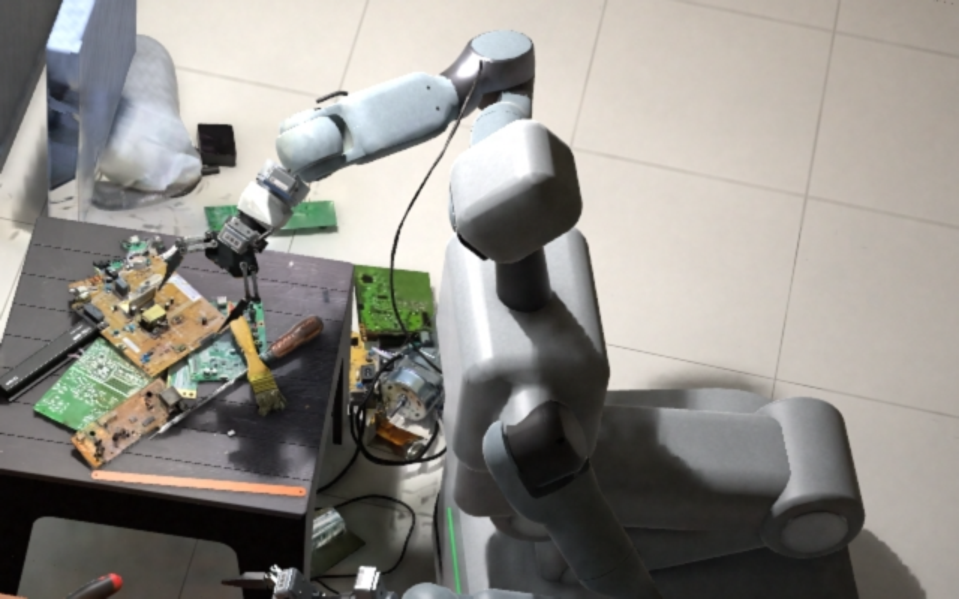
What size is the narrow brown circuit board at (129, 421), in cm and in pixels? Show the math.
Physical size ~ 17.2 cm
Edges: (81, 454), (176, 391)
Size in the image = sqrt((176 - 81)**2 + (454 - 391)**2) = 114 px
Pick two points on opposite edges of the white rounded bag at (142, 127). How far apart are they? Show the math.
Physical size ~ 14.2 cm
Edges: (112, 119), (193, 141)
Size in the image = sqrt((193 - 112)**2 + (141 - 119)**2) = 84 px
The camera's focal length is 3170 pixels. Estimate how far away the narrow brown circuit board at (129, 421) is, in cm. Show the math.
Distance from the camera = focal length * physical size / size in the image = 3170 * 17.2 / 114 = 478.3 cm
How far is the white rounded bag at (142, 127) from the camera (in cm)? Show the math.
Distance from the camera = focal length * physical size / size in the image = 3170 * 14.2 / 84 = 535.9 cm
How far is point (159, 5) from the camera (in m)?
5.68
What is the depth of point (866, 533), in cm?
504.9
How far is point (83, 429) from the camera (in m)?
4.54
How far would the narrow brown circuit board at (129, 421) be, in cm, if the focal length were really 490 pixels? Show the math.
Distance from the camera = focal length * physical size / size in the image = 490 * 17.2 / 114 = 73.9 cm
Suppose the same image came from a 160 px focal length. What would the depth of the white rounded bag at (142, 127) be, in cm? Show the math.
Distance from the camera = focal length * physical size / size in the image = 160 * 14.2 / 84 = 27.0 cm
